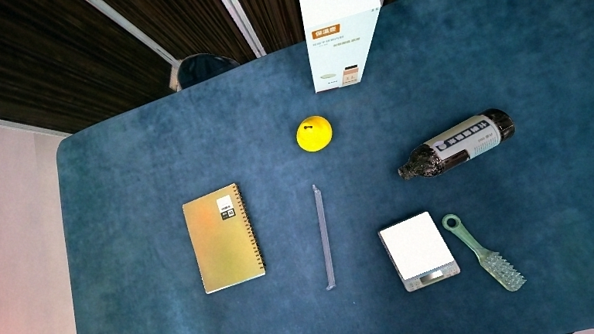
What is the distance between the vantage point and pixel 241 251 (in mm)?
491

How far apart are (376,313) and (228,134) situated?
0.503 metres

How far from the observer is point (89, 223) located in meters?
0.587

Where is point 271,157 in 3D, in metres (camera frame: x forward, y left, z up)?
(0.512, 0.060, 0.023)

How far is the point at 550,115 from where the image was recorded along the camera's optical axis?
1.376ft

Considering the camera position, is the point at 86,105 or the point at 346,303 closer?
the point at 346,303

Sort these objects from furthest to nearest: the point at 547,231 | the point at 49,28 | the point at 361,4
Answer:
1. the point at 49,28
2. the point at 547,231
3. the point at 361,4

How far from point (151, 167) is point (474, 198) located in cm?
73.6

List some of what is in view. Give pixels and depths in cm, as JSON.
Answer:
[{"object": "wrapped straw", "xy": [325, 236], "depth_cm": 46.0}, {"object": "yellow pear", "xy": [313, 130], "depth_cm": 41.8}, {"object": "tan spiral notebook", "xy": [213, 214], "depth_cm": 51.2}, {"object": "green long handled brush", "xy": [500, 268], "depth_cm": 39.5}, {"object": "digital scale", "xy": [415, 240], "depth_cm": 42.3}, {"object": "dark brown bottle", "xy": [476, 138], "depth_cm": 37.8}]

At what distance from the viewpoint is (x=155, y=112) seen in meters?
0.584

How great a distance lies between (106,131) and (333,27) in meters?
0.659

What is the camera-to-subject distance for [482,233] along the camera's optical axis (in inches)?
16.48

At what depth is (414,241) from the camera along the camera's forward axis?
42.3cm

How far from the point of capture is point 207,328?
49.7cm

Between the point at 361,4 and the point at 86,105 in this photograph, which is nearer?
the point at 361,4

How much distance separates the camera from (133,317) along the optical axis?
534 mm

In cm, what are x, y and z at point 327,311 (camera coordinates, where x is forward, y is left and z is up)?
(45.4, -6.3, -29.9)

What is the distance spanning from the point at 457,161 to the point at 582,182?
0.238 m
